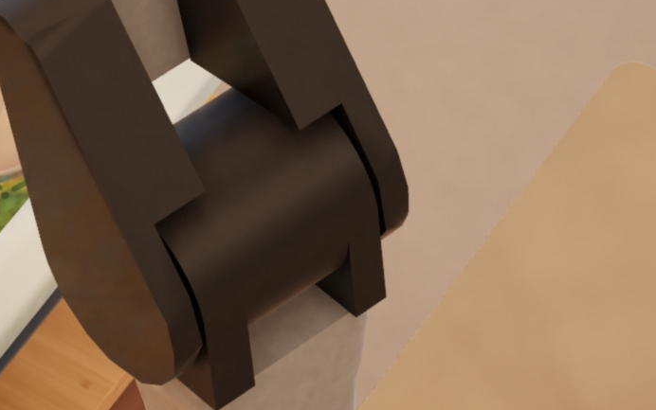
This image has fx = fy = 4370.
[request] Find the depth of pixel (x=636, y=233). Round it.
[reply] About 175 centimeters.
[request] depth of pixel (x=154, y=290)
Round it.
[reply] About 123 centimeters.
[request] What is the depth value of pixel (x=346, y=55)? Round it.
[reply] About 126 centimeters.
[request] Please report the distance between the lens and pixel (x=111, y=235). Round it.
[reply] About 124 centimeters.
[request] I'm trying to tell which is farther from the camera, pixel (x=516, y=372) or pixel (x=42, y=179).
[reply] Pixel (x=516, y=372).
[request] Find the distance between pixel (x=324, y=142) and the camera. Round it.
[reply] About 126 centimeters.
